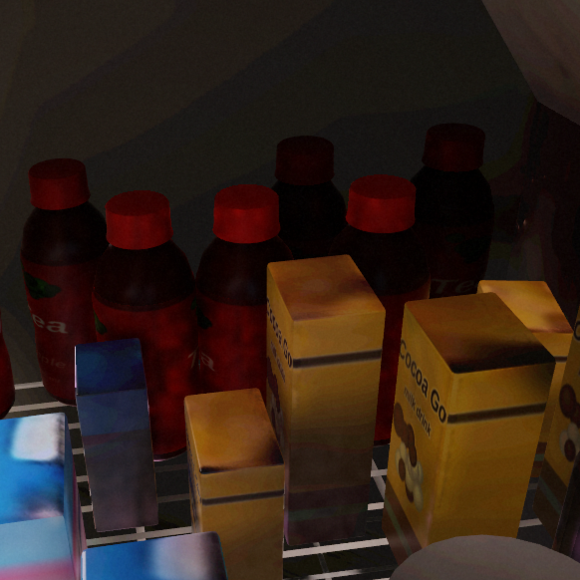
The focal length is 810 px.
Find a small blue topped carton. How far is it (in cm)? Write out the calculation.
Pixel: (102, 364)
Opposite edges: (105, 341), (126, 528)
Apparent span = sqrt((126 - 105)**2 + (528 - 341)**2) = 188 px
Real span ~ 8.8 cm
Distance = focal length * real span / apparent span = 810 * 8.8 / 188 = 37.9 cm
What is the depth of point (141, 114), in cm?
41.9
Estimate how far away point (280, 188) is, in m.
0.42
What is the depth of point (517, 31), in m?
0.39
